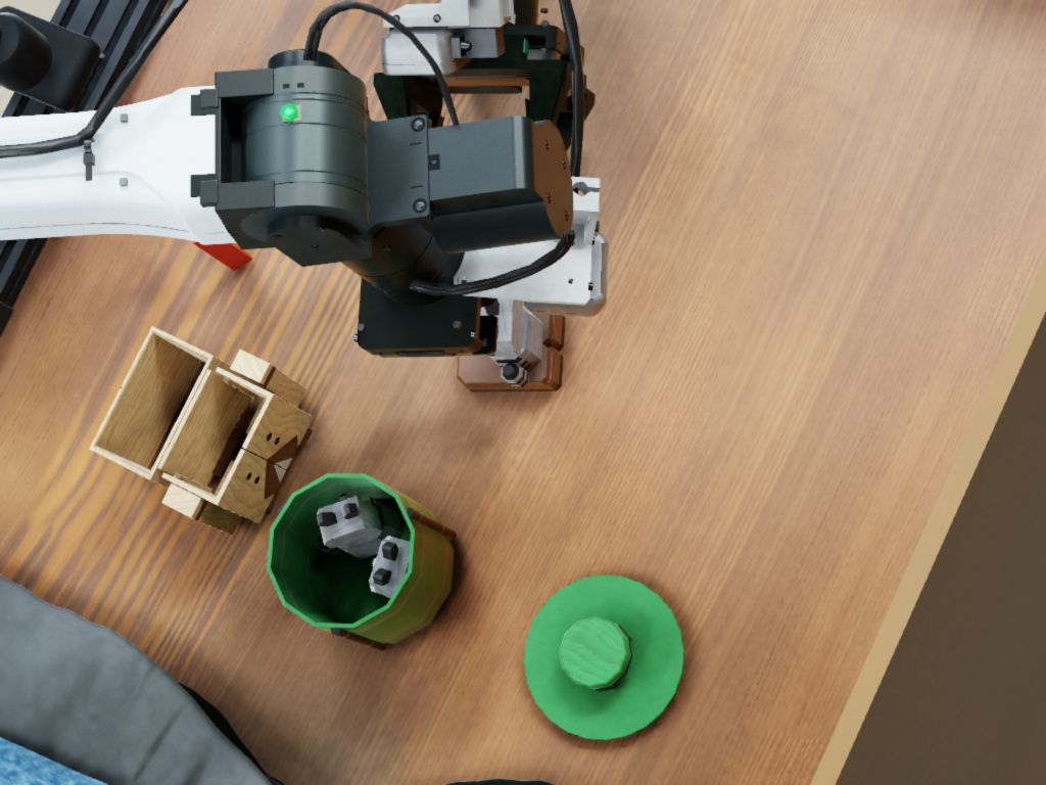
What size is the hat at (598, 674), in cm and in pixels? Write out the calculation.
Real size ≈ 9.4 cm
Edges: (578, 735), (630, 579)
Apparent size = sqrt((630 - 578)^2 + (735 - 579)^2) = 164 px
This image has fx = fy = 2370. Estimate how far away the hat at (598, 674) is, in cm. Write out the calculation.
Distance = focal length * real size / apparent size = 2370 * 9.4 / 164 = 135.8 cm
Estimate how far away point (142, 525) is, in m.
1.468
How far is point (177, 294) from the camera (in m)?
1.497
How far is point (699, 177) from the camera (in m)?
1.412
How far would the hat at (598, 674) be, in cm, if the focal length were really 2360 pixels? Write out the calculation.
Distance = focal length * real size / apparent size = 2360 * 9.4 / 164 = 135.3 cm
